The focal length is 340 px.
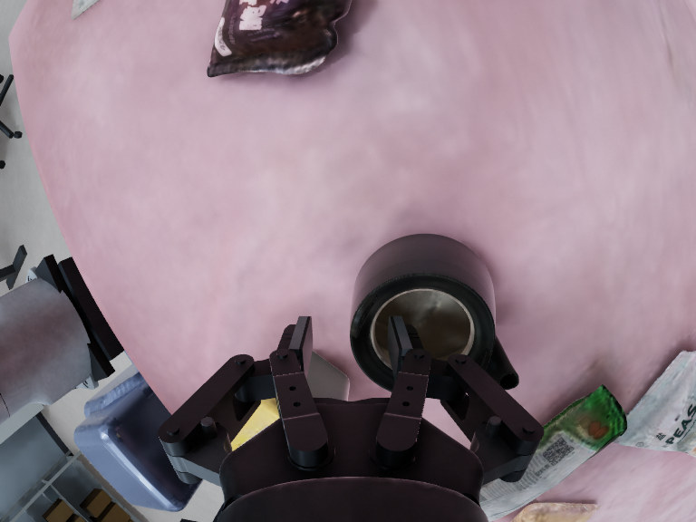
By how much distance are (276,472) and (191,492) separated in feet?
1.822

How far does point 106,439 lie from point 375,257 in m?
0.507

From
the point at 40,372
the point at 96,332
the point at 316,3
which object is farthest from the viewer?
the point at 96,332

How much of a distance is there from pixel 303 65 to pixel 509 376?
0.236 metres

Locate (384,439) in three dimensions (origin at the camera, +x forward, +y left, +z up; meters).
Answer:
(0.089, -0.011, -0.052)

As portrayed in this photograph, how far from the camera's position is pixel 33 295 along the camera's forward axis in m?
0.283

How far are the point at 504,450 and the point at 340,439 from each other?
0.058m

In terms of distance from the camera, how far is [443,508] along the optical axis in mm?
54

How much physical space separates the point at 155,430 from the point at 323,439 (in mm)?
535

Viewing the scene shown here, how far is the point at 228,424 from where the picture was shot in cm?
11.9

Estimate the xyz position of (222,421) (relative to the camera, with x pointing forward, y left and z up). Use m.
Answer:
(0.115, 0.049, -0.062)

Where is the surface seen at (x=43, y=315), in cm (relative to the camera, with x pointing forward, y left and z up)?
(27.6, 35.5, -6.4)

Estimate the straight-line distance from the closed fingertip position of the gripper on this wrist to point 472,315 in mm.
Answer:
68

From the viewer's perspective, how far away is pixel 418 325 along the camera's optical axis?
0.759 feet

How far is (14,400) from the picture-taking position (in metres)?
0.214

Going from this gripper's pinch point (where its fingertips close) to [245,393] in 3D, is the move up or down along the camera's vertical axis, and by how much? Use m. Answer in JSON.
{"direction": "down", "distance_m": 0.018}

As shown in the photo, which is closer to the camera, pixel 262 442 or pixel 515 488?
pixel 262 442

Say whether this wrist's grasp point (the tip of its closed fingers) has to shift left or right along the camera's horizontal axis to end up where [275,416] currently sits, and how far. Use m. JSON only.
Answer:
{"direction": "left", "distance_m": 0.046}

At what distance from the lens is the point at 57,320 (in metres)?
0.289

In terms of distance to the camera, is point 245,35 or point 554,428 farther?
point 554,428

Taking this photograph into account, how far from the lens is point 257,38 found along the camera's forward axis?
0.563 feet

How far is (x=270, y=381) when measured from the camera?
0.459ft

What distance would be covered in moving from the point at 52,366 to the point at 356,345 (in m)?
0.366

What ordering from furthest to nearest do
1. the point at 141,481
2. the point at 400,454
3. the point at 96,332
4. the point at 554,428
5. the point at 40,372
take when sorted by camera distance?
the point at 141,481 → the point at 96,332 → the point at 40,372 → the point at 554,428 → the point at 400,454

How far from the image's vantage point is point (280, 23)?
16.1cm

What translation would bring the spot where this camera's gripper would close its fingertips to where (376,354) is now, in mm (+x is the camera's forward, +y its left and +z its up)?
(6, -15, -13)
